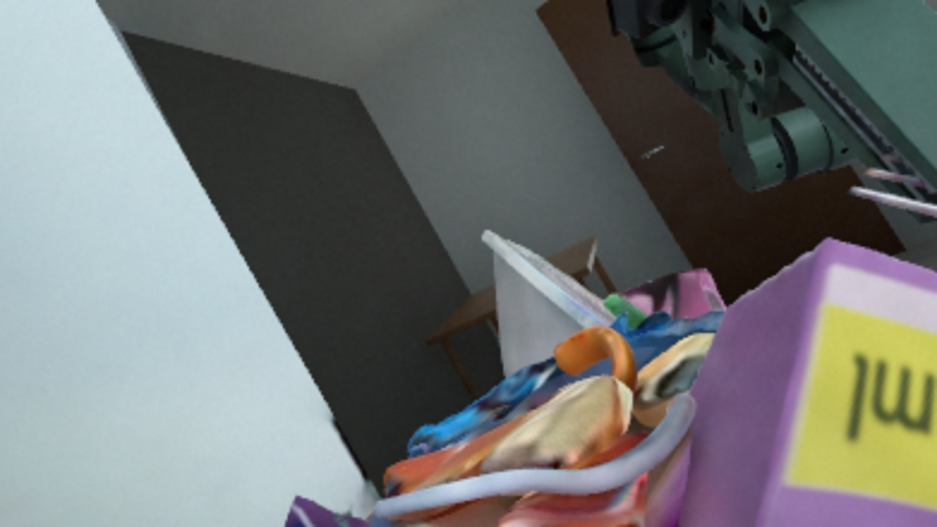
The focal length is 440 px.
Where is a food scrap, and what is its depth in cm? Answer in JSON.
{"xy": [535, 437], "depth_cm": 11.4}
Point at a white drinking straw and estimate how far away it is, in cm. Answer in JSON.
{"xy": [588, 485], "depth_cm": 8.4}
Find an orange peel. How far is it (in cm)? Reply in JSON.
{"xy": [595, 338], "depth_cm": 16.5}
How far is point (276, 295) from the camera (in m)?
1.732
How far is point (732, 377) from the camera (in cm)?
8.2
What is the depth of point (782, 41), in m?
0.155
